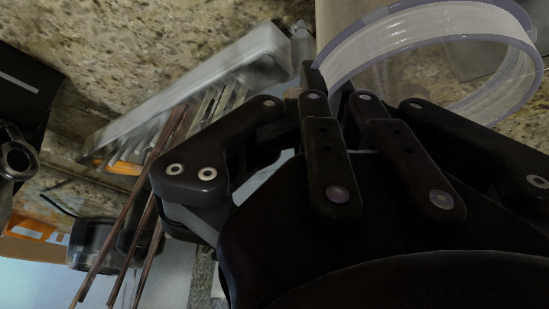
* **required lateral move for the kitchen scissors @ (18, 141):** Left.
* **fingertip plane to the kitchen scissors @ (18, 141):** 14.4 centimetres.
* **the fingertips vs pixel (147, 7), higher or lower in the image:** Lower.
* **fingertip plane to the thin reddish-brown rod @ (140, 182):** 9.7 centimetres.
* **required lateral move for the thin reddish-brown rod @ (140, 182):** Left.
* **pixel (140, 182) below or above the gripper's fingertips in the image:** Below.
